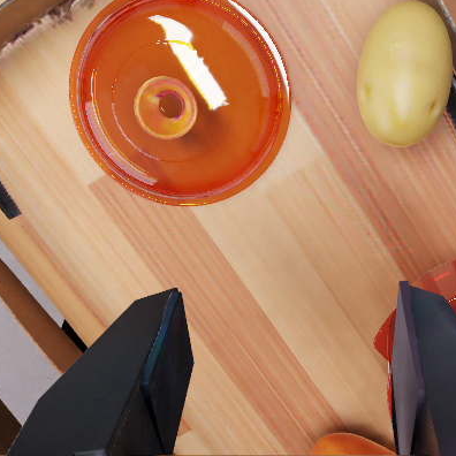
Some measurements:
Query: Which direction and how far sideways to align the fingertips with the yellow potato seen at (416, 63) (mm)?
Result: Taken left-right from the claw, the yellow potato seen at (416, 63) is located 38mm right.
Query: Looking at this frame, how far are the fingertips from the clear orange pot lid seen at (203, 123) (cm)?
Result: Measured at the fingertips, my distance to the clear orange pot lid seen at (203, 123) is 10.5cm.
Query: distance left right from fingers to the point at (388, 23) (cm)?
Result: The off-center distance of the point at (388, 23) from the gripper centerline is 3.0cm right.
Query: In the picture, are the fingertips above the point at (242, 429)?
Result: Yes.
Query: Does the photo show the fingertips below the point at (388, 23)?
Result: Yes.
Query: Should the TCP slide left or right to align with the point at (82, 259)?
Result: Relative to the end effector, the point at (82, 259) falls on the left.
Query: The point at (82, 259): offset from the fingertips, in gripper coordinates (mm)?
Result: In the tool frame, the offset from the fingertips to the point at (82, 259) is 92mm left, 57mm down and 100mm forward.
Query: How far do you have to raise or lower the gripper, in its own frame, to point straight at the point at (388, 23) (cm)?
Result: For the arm to point straight at the point at (388, 23), its up/down shift in the tool frame is 4.2cm up.
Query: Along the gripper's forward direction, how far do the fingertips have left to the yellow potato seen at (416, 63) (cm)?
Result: The approach depth from the fingertips to the yellow potato seen at (416, 63) is about 8.7cm.
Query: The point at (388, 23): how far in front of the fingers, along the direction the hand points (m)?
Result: The approach-axis offset between the TCP and the point at (388, 23) is 0.098m.
